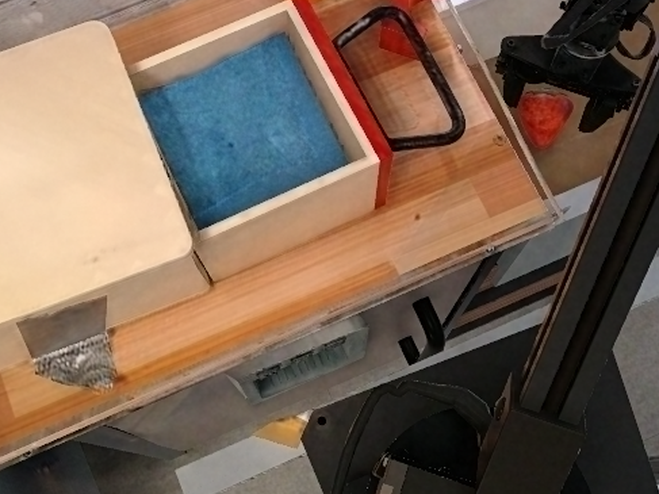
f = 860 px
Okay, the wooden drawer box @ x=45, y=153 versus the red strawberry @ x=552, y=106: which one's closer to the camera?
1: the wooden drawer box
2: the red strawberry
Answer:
1: the wooden drawer box
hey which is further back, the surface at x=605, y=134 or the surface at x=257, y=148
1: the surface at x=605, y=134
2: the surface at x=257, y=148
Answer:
1: the surface at x=605, y=134
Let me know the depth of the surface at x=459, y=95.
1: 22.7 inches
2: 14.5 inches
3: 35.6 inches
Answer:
1: 22.7 inches
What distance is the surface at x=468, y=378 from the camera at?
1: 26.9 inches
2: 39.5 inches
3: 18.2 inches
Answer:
3: 18.2 inches
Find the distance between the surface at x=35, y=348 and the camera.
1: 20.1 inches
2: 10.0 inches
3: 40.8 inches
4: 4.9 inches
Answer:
1: 20.1 inches
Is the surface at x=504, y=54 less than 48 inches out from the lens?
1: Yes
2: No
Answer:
1: Yes
